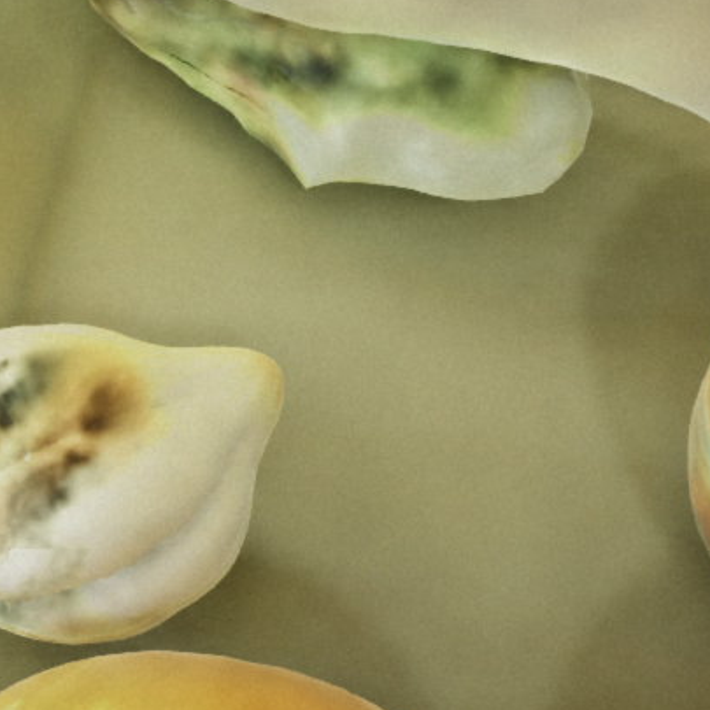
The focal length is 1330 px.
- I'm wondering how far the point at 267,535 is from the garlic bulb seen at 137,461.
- Roughly 2.7 inches.
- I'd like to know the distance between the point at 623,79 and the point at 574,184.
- They're about 2.3 inches apart.
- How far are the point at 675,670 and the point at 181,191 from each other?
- Estimated: 5.1 inches.
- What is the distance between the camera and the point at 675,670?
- Roughly 9.7 inches.
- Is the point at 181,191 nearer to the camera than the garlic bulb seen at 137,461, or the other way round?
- the garlic bulb seen at 137,461
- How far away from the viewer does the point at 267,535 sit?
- That's 9.3 inches.
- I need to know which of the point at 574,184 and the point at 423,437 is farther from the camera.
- The point at 574,184 lies farther out.
